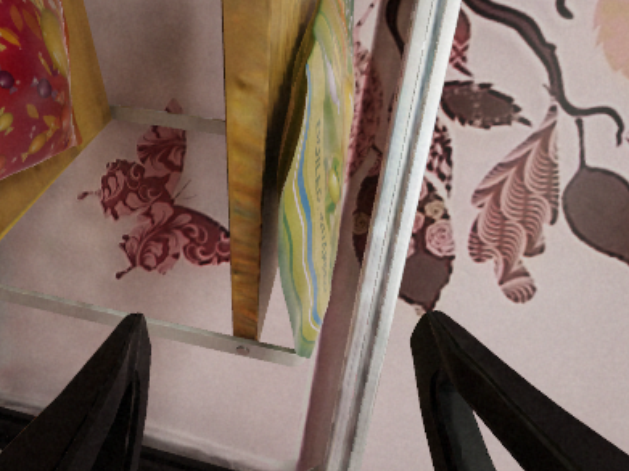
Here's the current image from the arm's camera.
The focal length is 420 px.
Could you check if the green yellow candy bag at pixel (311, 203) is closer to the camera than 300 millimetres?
Yes
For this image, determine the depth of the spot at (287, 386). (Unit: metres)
0.420 metres, roughly.
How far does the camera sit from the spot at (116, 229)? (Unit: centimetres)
Its depth is about 41.2 centimetres.
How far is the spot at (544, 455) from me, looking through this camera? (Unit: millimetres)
Estimated at 71 millimetres.
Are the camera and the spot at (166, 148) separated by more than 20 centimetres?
Yes
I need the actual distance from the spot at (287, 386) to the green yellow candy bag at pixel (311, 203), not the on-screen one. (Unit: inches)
I'd say 12.2 inches.
